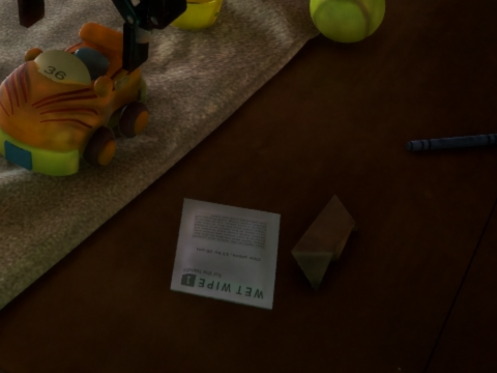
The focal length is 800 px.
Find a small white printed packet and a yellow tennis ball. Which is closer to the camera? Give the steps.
Small white printed packet: pixel (221, 249), depth ≈ 51.1 cm
Yellow tennis ball: pixel (339, 8), depth ≈ 67.5 cm
Comparison: 51.1 < 67.5
Closer to the camera: small white printed packet
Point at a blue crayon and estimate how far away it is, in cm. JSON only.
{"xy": [435, 142], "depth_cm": 59.6}
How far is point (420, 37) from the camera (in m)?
0.724
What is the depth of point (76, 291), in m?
0.487
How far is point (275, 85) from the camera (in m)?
0.661
